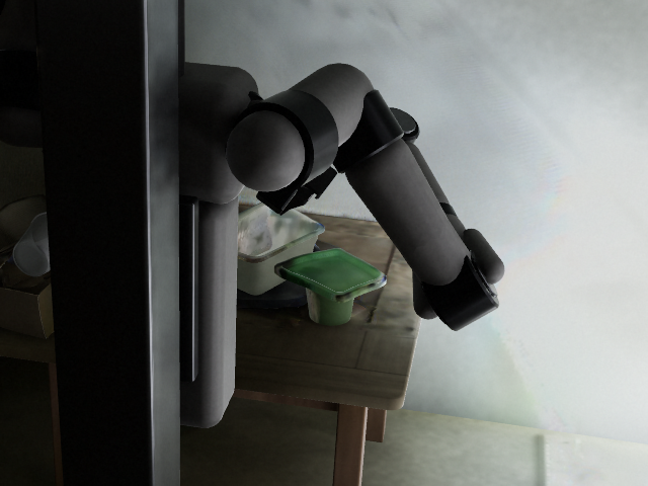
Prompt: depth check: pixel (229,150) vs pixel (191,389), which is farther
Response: My answer is pixel (191,389).

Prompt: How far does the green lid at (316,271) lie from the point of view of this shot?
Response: Its depth is about 1638mm.

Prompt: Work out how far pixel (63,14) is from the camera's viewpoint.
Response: Depth: 924mm.

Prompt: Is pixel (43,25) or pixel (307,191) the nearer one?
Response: Should be pixel (43,25).

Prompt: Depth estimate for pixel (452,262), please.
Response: Pixel (452,262) sits about 1229mm away.

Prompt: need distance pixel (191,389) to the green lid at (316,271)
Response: About 452mm.

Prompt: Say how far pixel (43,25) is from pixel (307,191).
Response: Roughly 662mm in a straight line.

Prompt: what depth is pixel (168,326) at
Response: 1103mm.

